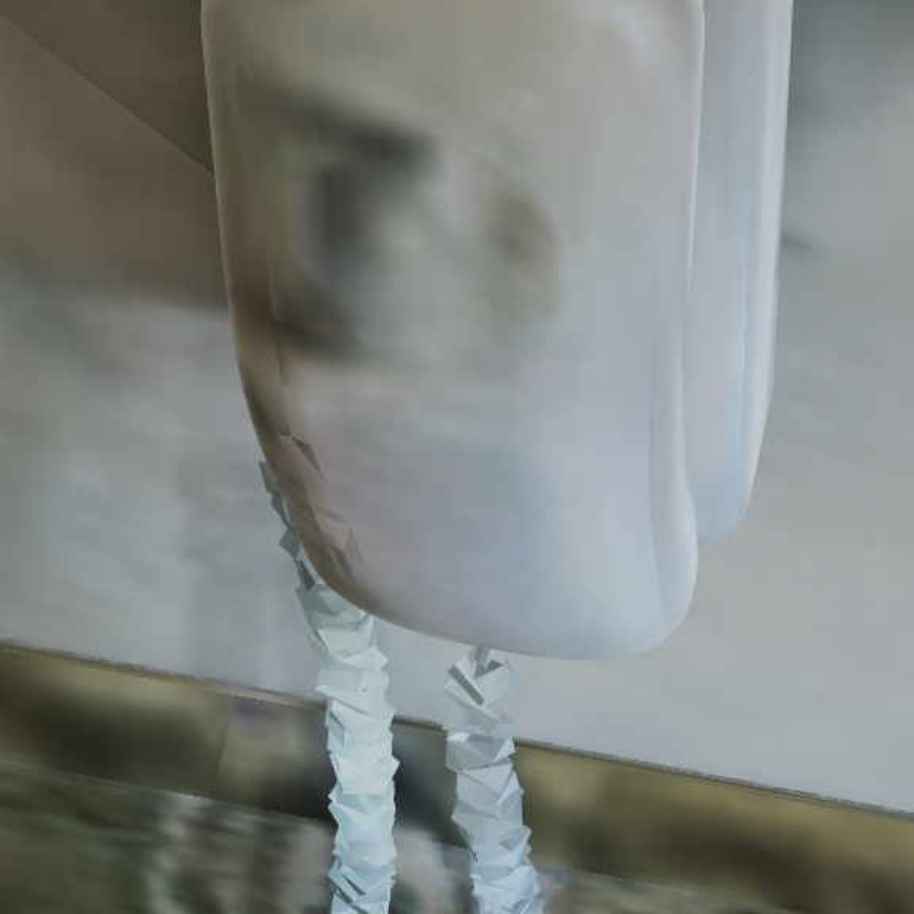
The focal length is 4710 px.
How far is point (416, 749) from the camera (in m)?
0.872
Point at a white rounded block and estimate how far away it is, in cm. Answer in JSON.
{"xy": [402, 311], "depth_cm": 56.2}
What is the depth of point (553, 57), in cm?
51.5
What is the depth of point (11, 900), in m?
0.950
